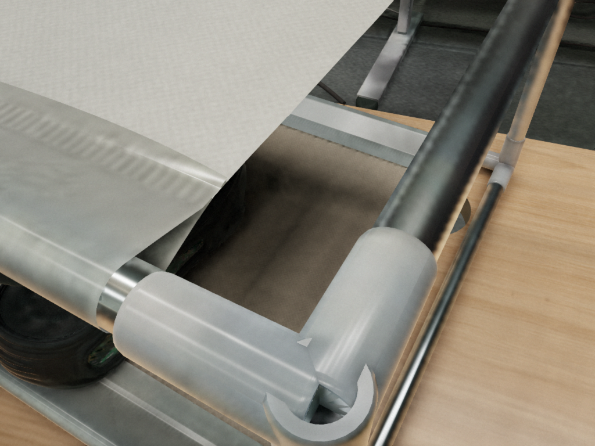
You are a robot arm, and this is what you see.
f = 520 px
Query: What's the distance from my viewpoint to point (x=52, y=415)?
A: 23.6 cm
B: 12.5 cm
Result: A
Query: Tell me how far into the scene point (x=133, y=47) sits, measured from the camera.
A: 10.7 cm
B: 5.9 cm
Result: A
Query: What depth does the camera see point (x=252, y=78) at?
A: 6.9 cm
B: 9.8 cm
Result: B
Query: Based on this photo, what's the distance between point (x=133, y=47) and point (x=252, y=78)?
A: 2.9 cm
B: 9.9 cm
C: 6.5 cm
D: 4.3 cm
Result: A
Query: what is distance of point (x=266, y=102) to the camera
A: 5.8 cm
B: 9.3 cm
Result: B
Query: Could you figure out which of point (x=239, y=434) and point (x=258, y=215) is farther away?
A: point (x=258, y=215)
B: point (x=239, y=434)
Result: A
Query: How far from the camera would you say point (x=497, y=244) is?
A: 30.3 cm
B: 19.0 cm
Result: A
